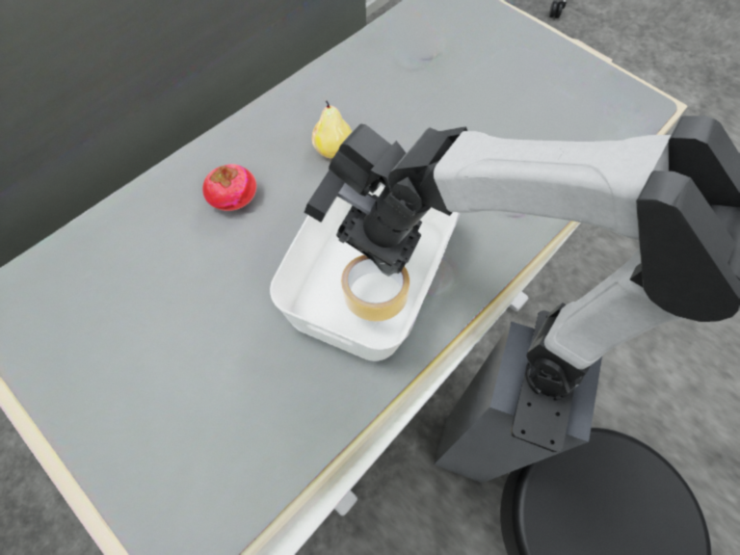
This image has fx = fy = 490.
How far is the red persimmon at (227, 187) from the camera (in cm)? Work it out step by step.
Physical span ≈ 8.7 cm
Edges: (202, 187), (256, 187)
Span in the image = 256 - 202 = 54 px
Distance = focal length × physical span / span in the image = 490 × 8.7 / 54 = 78.9 cm
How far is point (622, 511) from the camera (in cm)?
113.5
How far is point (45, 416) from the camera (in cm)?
70.0
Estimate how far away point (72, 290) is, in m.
0.790
